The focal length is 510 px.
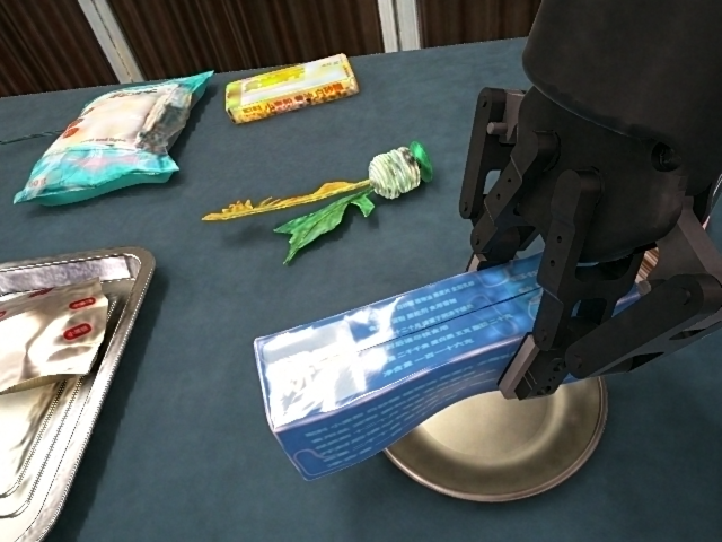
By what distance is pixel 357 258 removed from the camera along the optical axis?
40.4cm

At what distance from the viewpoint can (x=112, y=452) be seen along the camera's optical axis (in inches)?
12.63

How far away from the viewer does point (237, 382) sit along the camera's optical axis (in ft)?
1.120

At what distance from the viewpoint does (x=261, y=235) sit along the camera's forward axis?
0.443 metres

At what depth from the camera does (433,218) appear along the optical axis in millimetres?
421

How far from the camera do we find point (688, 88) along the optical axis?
12.8 centimetres

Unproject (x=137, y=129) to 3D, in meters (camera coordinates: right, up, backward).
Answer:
(-0.235, 0.149, -0.540)

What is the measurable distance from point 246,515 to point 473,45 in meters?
0.570

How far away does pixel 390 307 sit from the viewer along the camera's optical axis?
0.757ft

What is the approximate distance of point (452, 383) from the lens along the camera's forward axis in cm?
21.8

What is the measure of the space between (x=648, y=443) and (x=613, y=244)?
161 mm

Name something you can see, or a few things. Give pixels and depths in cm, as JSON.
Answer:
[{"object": "blue biscuit box", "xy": [332, 412], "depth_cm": 19.9}, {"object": "yellow snack packet", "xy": [275, 89], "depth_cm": 58.7}]

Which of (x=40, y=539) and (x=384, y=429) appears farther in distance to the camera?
(x=40, y=539)

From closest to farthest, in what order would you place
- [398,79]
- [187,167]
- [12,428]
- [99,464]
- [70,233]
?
[99,464] < [12,428] < [70,233] < [187,167] < [398,79]

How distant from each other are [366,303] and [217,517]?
165 mm

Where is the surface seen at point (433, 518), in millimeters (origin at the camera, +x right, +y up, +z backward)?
(37, -126, -262)

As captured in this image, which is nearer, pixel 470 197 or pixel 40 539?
pixel 470 197

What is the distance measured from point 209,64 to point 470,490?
735mm
